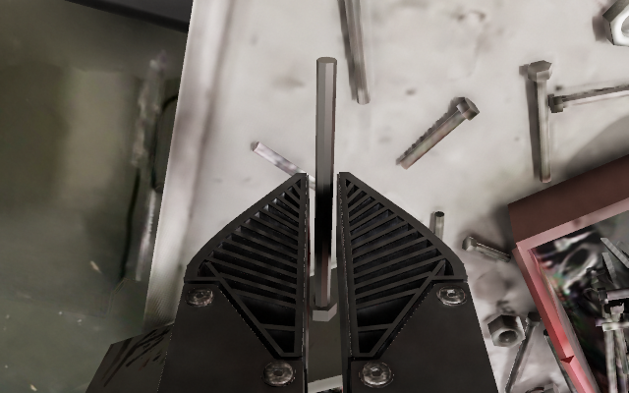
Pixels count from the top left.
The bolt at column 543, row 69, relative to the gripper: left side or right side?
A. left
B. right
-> B
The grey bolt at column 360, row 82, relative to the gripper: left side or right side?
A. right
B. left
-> A
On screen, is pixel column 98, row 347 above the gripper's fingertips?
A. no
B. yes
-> A
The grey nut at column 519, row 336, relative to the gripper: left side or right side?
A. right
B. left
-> A
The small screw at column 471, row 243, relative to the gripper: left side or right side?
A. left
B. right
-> B
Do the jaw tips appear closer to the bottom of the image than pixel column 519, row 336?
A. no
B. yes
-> A
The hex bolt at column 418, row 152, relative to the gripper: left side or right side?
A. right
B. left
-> A
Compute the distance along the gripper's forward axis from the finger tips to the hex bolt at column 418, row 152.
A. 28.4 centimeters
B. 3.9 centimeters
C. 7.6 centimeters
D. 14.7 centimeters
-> C
